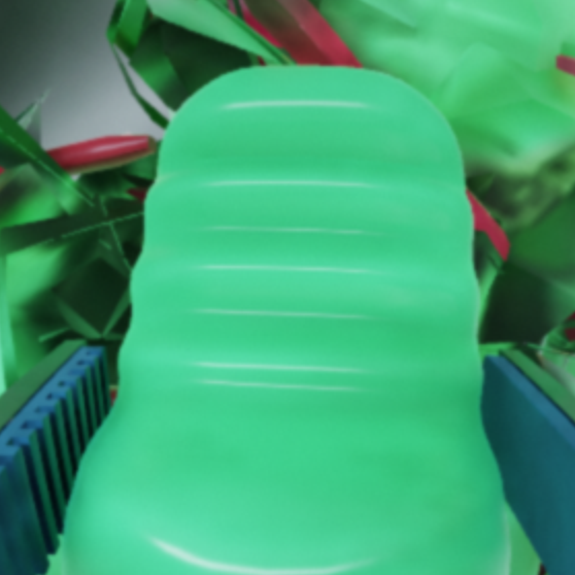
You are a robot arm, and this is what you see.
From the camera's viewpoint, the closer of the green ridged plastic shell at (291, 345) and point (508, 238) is the green ridged plastic shell at (291, 345).
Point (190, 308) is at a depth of 8 centimetres.
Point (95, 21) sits 23 centimetres from the camera.
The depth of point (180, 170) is 9 centimetres.
